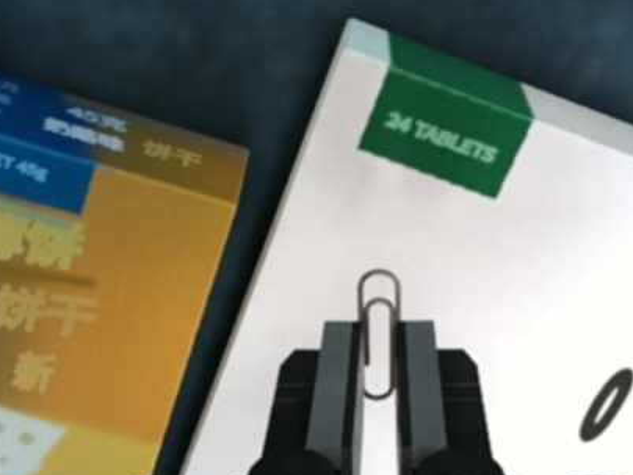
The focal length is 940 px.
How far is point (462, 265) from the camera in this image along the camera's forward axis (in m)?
0.201

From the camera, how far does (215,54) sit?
207 millimetres

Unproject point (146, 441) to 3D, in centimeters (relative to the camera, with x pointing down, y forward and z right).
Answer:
(4.8, 22.3, -4.0)

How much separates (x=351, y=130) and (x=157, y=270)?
0.166 feet

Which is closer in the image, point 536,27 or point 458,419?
point 458,419

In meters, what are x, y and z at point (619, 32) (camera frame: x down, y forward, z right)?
(-0.044, 0.197, 0.065)

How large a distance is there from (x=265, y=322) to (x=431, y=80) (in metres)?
0.067

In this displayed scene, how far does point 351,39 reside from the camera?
0.610 ft

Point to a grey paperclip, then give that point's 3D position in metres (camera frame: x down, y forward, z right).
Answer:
[361, 314], at (0.014, 0.165, 0.008)

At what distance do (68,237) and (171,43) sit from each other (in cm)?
4.7

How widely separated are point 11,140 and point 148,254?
35mm

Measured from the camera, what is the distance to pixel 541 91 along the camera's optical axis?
0.203 metres

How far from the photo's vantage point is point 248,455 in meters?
0.231

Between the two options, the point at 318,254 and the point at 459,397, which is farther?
the point at 318,254

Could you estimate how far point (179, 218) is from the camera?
0.194 metres

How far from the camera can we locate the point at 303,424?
5.71 inches

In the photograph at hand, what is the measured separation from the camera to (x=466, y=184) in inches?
7.57
